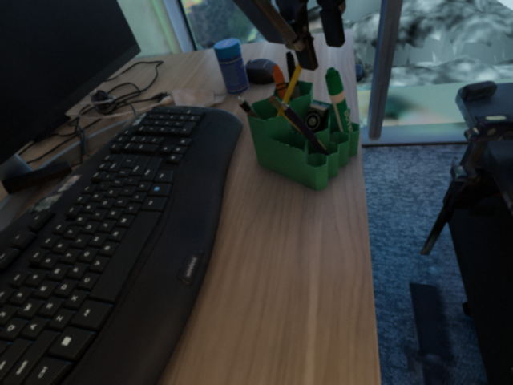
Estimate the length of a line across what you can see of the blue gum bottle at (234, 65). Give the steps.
Physical size ≈ 5.1 cm
Edge pixels: (220, 69), (244, 63)
Size in pixels = √((244 - 220)² + (69 - 63)²) = 25 px
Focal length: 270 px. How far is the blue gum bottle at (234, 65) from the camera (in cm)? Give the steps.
Distance from the camera = focal length × physical size / size in pixels = 270 × 5.1 / 25 = 55.1 cm
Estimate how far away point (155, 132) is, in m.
0.45
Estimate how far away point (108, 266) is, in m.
0.28
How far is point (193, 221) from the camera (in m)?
0.33
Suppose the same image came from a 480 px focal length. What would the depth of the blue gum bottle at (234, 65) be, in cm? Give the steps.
Distance from the camera = focal length × physical size / size in pixels = 480 × 5.1 / 25 = 97.9 cm
